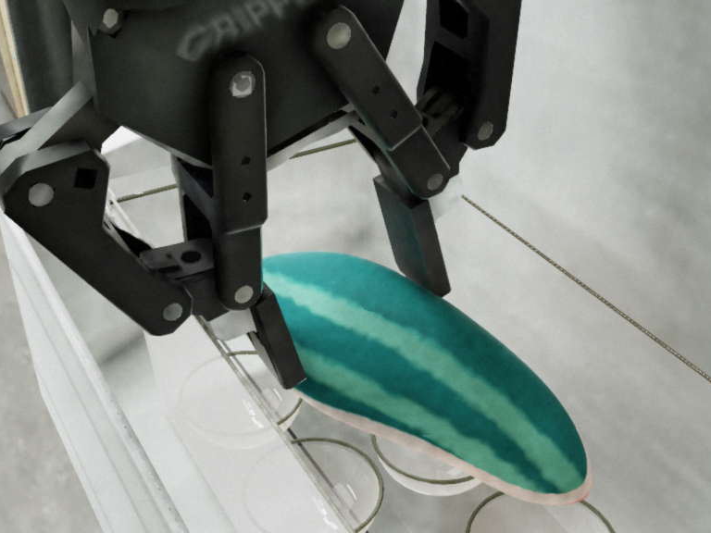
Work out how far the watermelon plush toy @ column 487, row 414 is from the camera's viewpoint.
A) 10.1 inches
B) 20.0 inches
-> A
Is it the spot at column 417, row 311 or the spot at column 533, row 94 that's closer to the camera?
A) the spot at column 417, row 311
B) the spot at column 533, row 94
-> A
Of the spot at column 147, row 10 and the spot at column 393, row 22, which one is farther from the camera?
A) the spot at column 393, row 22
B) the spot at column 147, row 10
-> A
